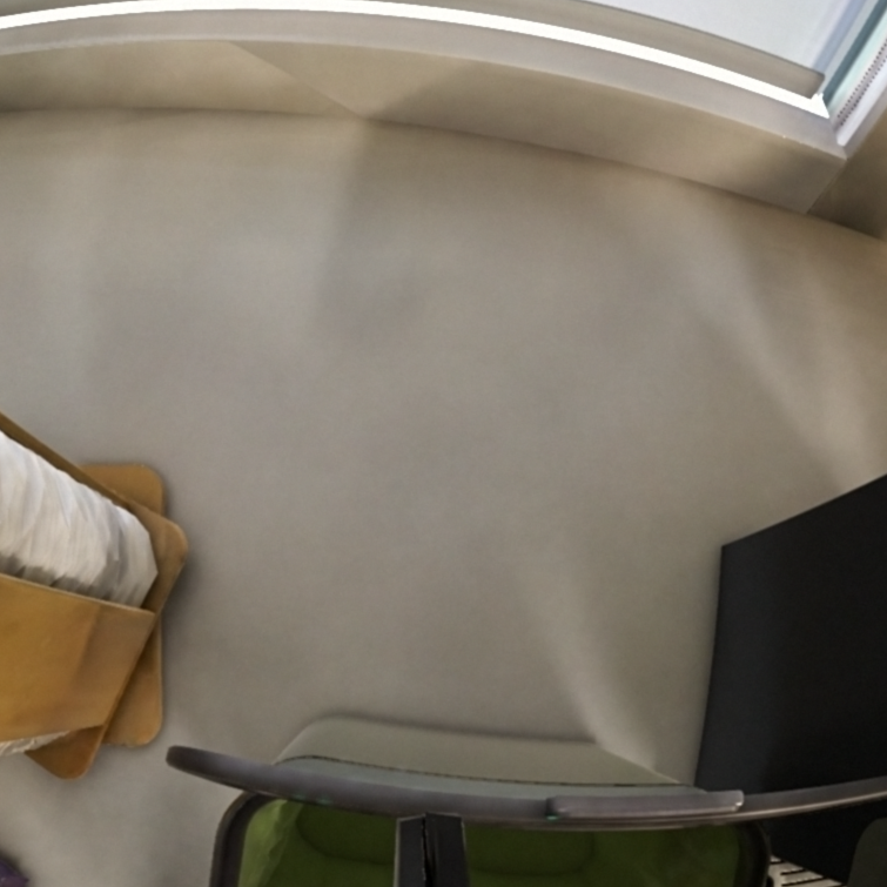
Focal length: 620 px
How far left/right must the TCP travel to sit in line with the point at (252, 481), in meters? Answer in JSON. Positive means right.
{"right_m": -0.13}
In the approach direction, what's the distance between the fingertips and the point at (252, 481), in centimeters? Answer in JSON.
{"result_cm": 37}
